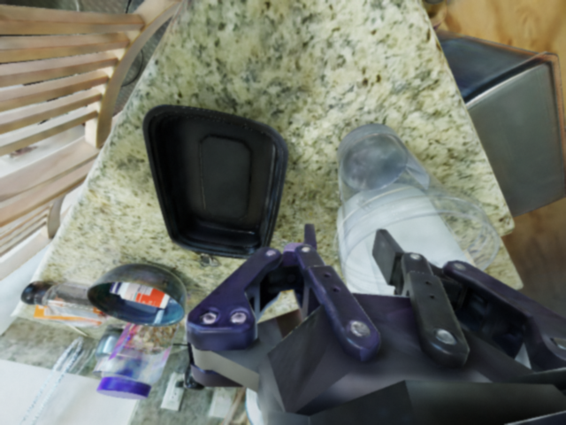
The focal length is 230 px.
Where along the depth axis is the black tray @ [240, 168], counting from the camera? 11.9 in
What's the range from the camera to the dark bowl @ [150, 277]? 16.7 in
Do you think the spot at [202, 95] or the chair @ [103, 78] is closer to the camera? the spot at [202, 95]
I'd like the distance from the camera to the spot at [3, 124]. 13.0 in
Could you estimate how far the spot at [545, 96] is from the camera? 19.6 in
